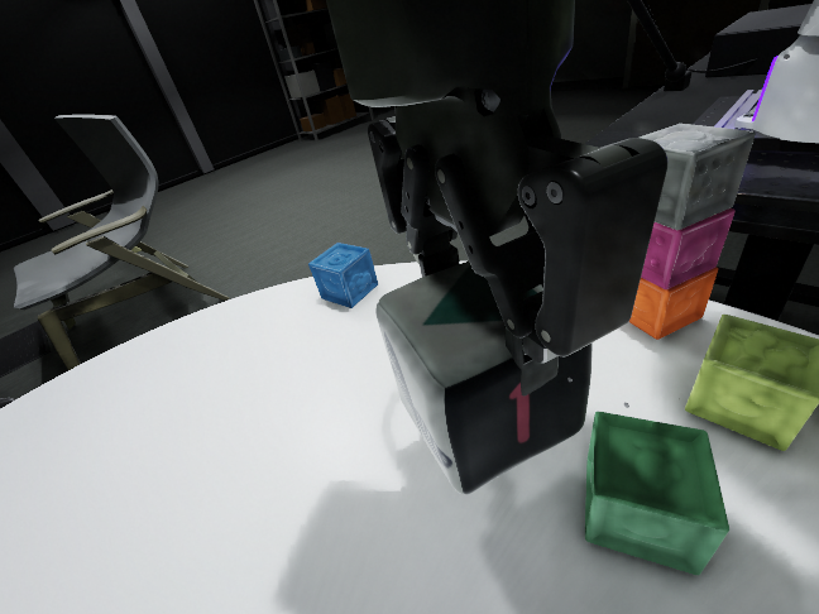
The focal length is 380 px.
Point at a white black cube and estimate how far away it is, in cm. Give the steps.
Location: (416, 322)
Edges: (440, 271), (542, 452)
Size in the image = √((542 − 440)² + (452 − 271)²) = 208 px
Physical size ≈ 10.1 cm
Distance = focal length × physical size / size in the image = 380 × 10.1 / 208 = 18.5 cm
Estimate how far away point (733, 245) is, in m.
1.587
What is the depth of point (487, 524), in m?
0.241
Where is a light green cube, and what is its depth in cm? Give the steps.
Location: (781, 369)
Edges: (741, 434), (782, 328)
Size in the image = √((782 − 741)² + (434 − 328)²) = 114 px
Physical size ≈ 7.5 cm
Distance = focal length × physical size / size in the image = 380 × 7.5 / 114 = 25.0 cm
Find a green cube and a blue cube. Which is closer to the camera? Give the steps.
Green cube: at (650, 487), depth ≈ 19.4 cm
Blue cube: at (338, 268), depth ≈ 44.4 cm
Depths: 19.4 < 44.4
Closer to the camera: green cube
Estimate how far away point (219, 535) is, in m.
0.269
